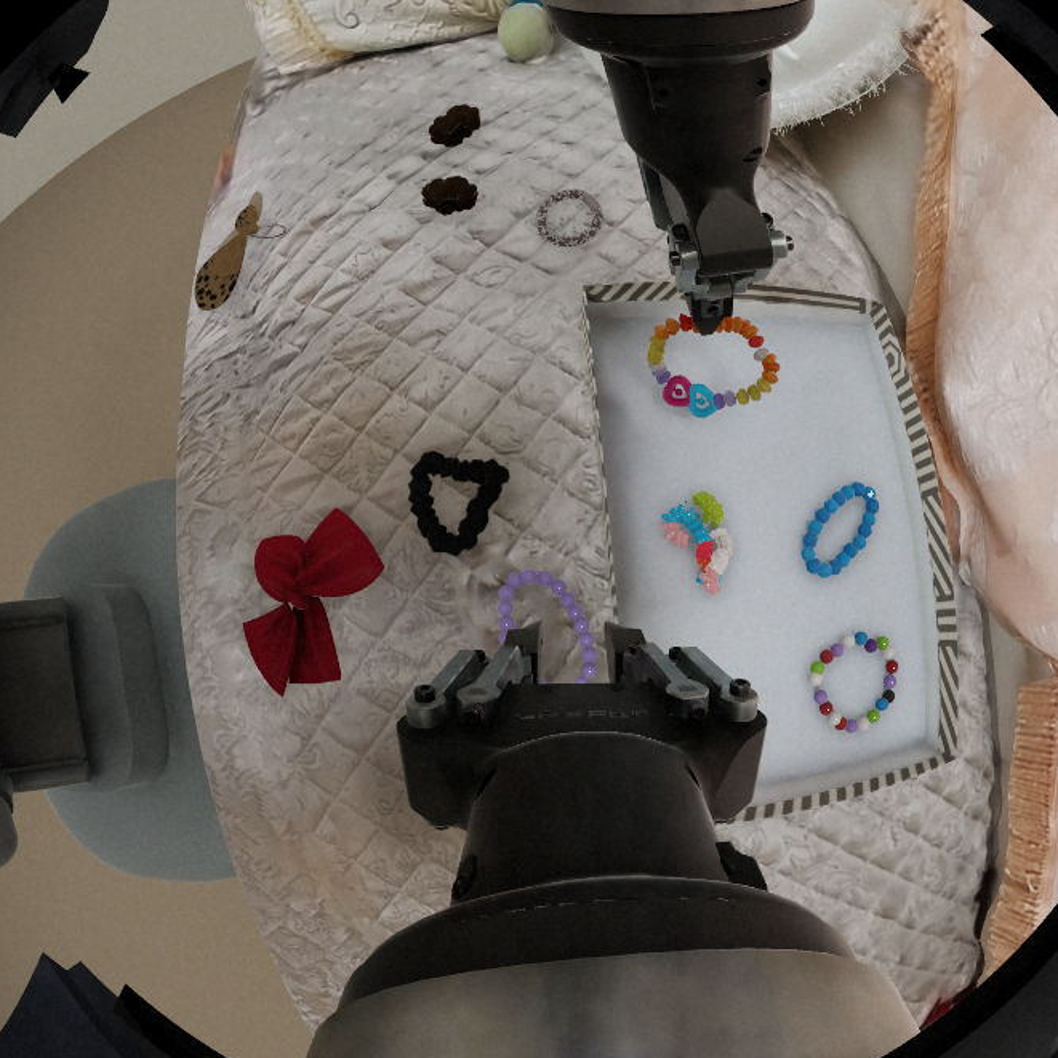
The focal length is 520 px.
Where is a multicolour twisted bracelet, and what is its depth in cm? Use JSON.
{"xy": [709, 565], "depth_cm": 29.8}
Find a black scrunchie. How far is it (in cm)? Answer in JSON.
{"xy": [428, 520], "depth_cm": 30.5}
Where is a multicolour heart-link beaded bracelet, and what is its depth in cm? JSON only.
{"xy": [661, 375], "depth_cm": 27.8}
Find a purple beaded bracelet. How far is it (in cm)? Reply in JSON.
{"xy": [588, 669], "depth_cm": 30.1}
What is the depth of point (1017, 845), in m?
0.244
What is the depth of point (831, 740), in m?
0.300
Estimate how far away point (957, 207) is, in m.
0.226
